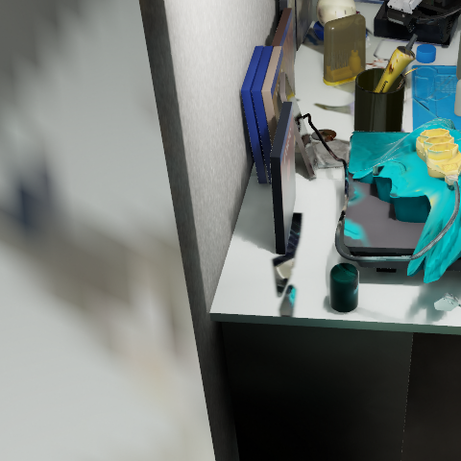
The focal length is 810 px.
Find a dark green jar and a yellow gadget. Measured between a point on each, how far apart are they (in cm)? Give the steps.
Dark green jar: at (339, 282), depth ~ 102.2 cm
Yellow gadget: at (448, 157), depth ~ 106.1 cm
Offset in the image plane ~ 21.7 cm
Depth offset = 106.1 - 102.2 = 3.9 cm
Distance = sqrt(offset in the image plane**2 + depth offset**2) = sqrt(21.7**2 + 3.9**2) = 22.0 cm
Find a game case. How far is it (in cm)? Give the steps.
Location: (280, 210)
Edge pixels: (280, 110), (286, 253)
Size in pixels = sqrt((286 - 280)**2 + (253 - 110)**2) = 143 px
True size ~ 20.0 cm
Depth = focal length * true size / size in pixels = 810 * 20.0 / 143 = 113.3 cm
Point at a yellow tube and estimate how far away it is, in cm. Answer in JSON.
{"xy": [392, 67], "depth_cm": 128.5}
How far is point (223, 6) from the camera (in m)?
1.038
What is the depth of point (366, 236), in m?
1.066
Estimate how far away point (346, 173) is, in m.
1.165
